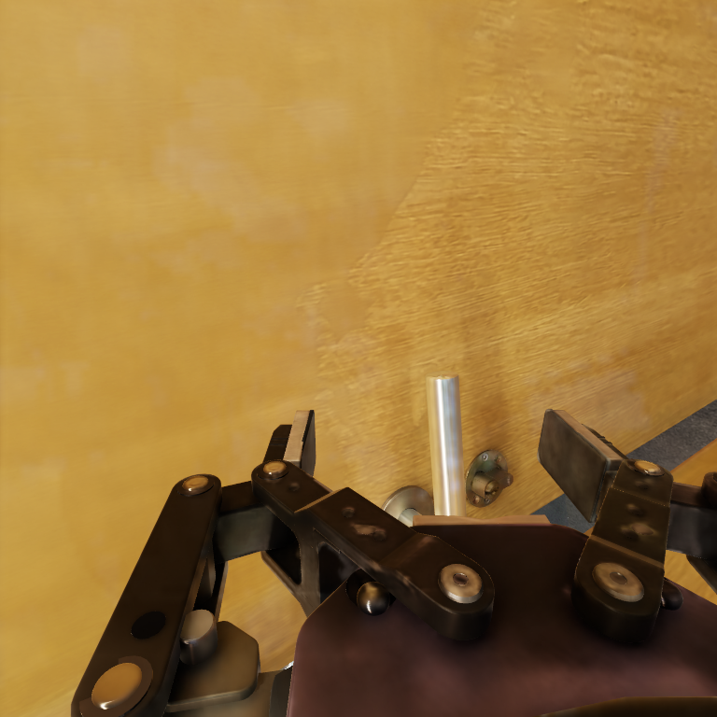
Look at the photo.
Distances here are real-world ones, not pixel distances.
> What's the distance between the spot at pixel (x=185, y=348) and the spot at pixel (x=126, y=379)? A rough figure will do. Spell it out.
Three centimetres
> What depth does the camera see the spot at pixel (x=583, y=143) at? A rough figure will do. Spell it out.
Thirty-four centimetres
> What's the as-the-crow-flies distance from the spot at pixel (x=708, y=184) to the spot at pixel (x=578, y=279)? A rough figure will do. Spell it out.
Twenty-four centimetres
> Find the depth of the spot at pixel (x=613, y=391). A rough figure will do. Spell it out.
Forty-two centimetres
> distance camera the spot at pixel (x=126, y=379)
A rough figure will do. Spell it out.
Twenty centimetres
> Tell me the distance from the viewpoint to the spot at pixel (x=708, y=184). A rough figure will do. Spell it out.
Forty-five centimetres
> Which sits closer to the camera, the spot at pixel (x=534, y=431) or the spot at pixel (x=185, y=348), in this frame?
The spot at pixel (x=185, y=348)
